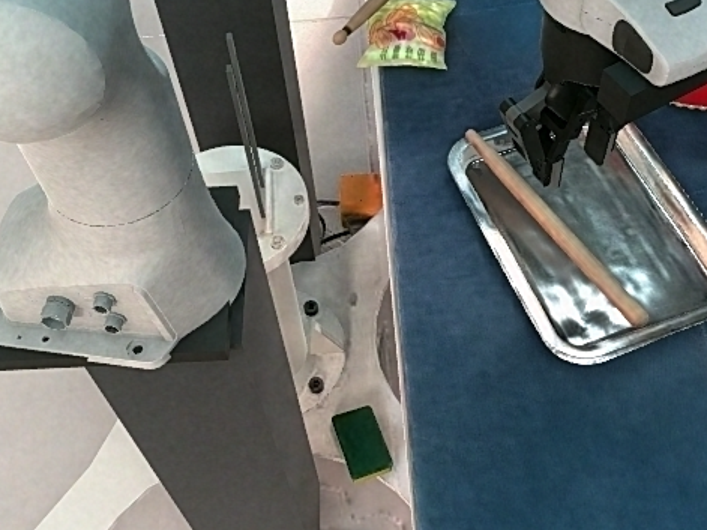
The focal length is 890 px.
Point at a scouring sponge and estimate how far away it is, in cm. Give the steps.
Location: (353, 427)
Endpoints: (351, 410), (374, 477)
Span in pixels = √((374 - 351)² + (477 - 410)²) = 71 px
Actual span ≈ 10.6 cm
Depth = focal length × actual span / span in pixels = 890 × 10.6 / 71 = 132.9 cm
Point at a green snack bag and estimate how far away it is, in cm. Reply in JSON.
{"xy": [419, 15], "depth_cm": 91.2}
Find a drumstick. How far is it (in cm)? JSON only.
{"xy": [635, 320], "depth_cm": 71.1}
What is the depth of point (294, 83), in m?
1.313
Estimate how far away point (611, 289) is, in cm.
72.4
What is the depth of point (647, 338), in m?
0.696
